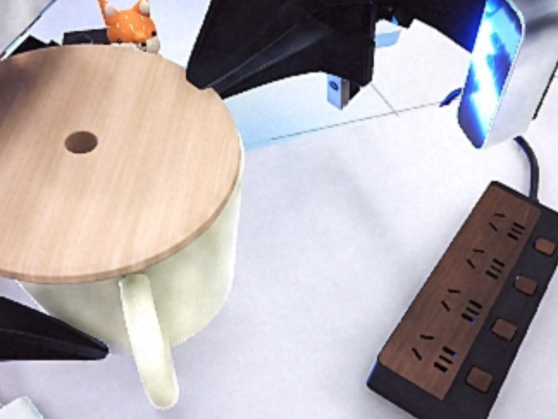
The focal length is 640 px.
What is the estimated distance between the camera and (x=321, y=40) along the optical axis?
0.870 feet

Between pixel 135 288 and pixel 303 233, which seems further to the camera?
pixel 303 233

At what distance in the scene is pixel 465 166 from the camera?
1.696ft

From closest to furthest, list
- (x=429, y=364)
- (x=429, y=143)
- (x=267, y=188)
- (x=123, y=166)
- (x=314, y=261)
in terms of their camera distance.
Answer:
(x=123, y=166)
(x=429, y=364)
(x=314, y=261)
(x=267, y=188)
(x=429, y=143)

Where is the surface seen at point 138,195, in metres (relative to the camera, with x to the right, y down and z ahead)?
(-0.043, -0.004, 0.206)

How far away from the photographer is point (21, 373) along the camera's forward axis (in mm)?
354

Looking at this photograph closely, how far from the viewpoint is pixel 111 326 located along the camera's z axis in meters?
0.238

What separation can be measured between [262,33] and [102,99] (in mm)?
61

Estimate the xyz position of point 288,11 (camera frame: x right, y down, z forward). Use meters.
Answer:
(0.004, -0.071, 0.236)

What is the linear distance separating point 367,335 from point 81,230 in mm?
240

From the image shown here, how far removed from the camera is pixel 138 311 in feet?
0.643

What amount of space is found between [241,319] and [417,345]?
0.354 feet

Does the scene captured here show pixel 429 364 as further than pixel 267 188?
No

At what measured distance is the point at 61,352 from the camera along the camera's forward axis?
252 millimetres

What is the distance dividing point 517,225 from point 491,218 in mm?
19

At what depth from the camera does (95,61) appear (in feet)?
0.798

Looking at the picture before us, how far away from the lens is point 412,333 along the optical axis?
1.193 feet
